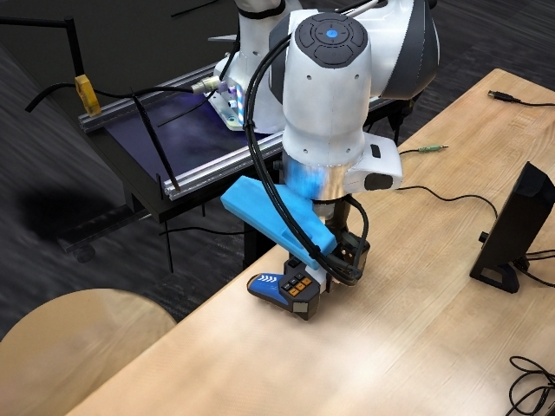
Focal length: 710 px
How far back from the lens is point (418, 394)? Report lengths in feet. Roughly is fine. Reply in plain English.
Point (418, 394) lies at roughly 3 ft from the camera.
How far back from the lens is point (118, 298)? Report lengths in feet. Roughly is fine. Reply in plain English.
Point (118, 298) lies at roughly 4 ft from the camera.
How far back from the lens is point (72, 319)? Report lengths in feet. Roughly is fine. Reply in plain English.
Point (72, 319) lies at roughly 4 ft from the camera.
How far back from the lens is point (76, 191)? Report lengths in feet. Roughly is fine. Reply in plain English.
Point (76, 191) lies at roughly 8 ft from the camera.
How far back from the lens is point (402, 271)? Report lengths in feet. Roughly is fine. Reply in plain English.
Point (402, 271) lies at roughly 3 ft from the camera.
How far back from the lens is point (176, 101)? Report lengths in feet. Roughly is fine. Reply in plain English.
Point (176, 101) lies at roughly 5 ft from the camera.
